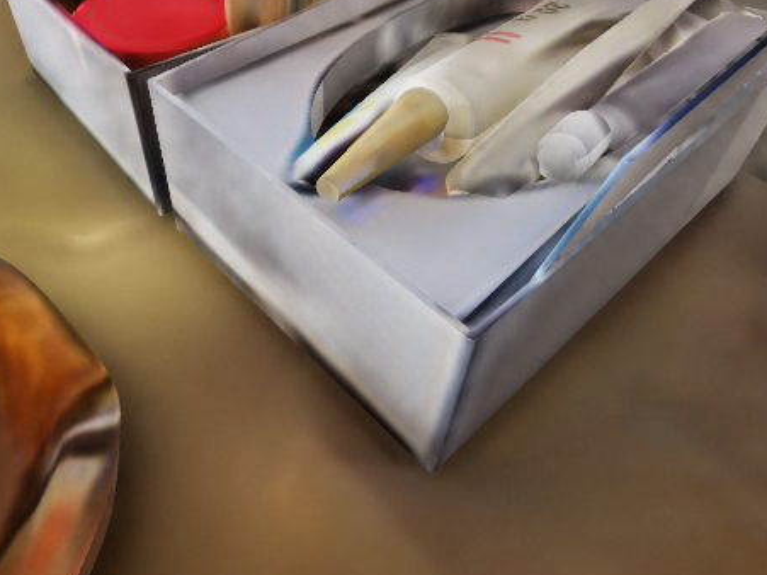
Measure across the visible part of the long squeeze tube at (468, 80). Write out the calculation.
True size ~ 2.6 cm
Edge pixels: (447, 56), (502, 120)
Size in pixels = sqrt((502 - 447)**2 + (120 - 56)**2) = 84 px
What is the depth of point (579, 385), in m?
0.184
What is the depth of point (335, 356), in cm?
17.4
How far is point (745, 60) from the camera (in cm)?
12.9
